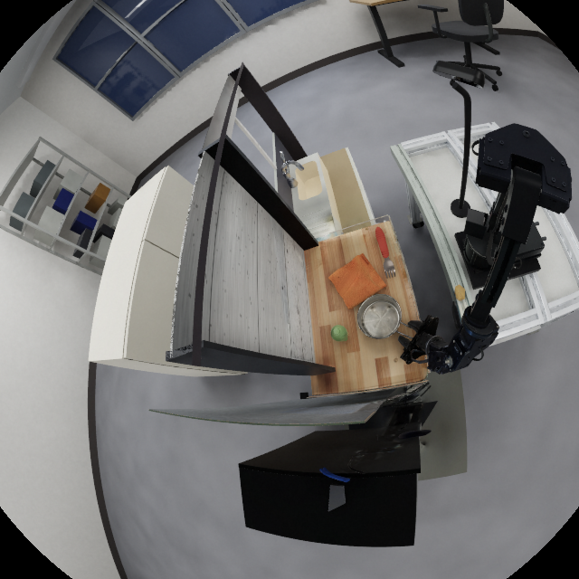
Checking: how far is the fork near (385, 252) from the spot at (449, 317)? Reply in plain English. It's about 56.6 cm.
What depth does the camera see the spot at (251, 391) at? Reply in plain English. Around 118.5 cm.
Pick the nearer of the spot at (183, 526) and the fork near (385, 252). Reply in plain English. The fork near (385, 252).
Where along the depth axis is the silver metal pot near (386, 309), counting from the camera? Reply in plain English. The silver metal pot near (386, 309) sits about 51.6 cm away.
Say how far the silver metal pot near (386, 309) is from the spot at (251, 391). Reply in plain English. It's about 91.4 cm.
